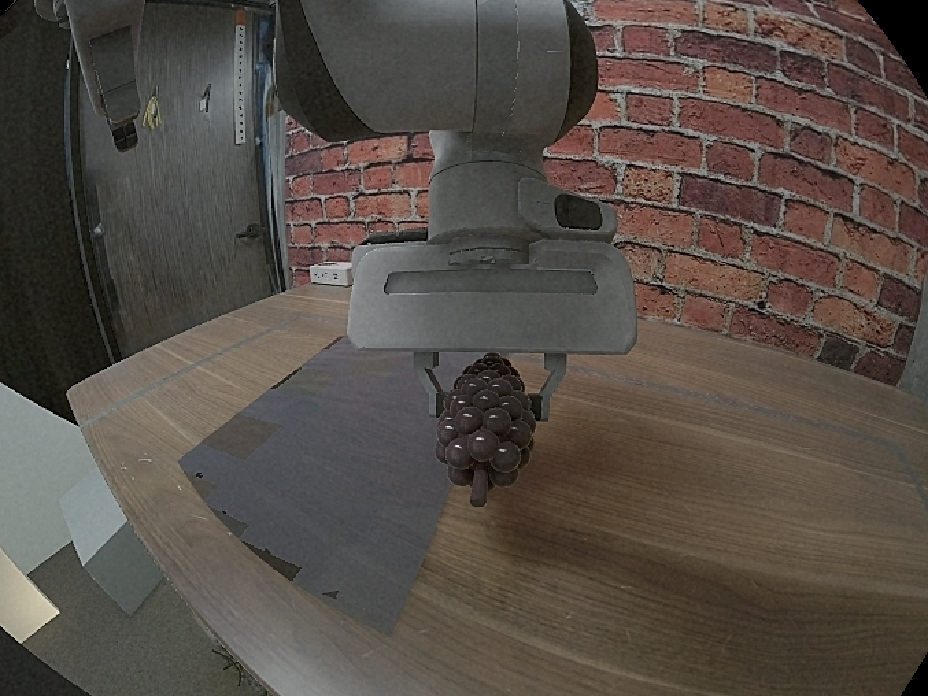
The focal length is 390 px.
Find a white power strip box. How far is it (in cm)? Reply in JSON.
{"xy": [322, 273], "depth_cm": 93.3}
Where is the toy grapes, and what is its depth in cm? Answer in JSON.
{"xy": [499, 417], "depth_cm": 21.1}
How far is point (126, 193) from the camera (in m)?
1.22
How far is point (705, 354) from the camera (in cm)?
51.4
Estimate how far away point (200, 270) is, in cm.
170.0
